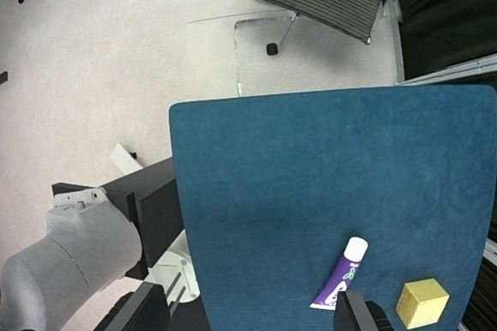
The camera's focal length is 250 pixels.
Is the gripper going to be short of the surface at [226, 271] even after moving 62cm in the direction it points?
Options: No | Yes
No
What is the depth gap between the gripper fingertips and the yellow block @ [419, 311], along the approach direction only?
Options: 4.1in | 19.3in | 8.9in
8.9in
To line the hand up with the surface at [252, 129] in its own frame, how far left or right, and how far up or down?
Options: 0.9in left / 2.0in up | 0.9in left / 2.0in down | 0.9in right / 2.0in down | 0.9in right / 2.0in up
0.9in left / 2.0in up
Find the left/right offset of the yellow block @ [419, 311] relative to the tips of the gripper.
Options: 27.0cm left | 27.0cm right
27.0cm right
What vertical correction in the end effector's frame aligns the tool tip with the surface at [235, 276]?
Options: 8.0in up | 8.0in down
8.0in down
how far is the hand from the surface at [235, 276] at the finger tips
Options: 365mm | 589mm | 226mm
365mm
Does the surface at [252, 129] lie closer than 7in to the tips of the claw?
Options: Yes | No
No
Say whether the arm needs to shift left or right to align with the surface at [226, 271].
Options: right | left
left
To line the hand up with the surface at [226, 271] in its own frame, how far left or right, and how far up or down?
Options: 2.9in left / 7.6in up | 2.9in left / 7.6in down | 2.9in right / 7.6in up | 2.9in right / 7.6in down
2.9in left / 7.6in down
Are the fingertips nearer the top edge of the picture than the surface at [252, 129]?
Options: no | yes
no
